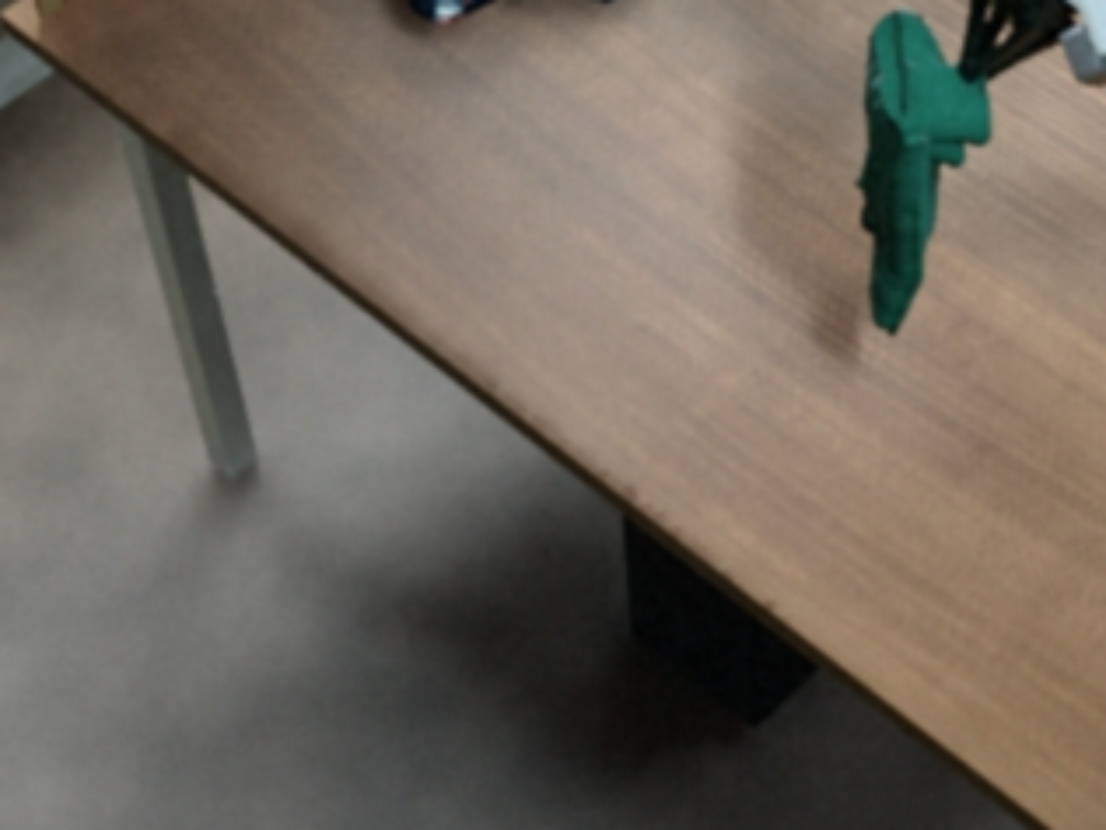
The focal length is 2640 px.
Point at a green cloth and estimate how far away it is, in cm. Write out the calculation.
Location: (904, 50)
Edge pixels: (911, 304), (934, 38)
Size in the image = sqrt((934 - 911)**2 + (304 - 38)**2) = 267 px
Physical size ~ 21.0 cm
Distance = focal length * physical size / size in the image = 2640 * 21.0 / 267 = 207.6 cm
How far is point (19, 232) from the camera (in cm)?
340.8
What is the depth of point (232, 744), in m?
2.896
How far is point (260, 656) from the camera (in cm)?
296.6
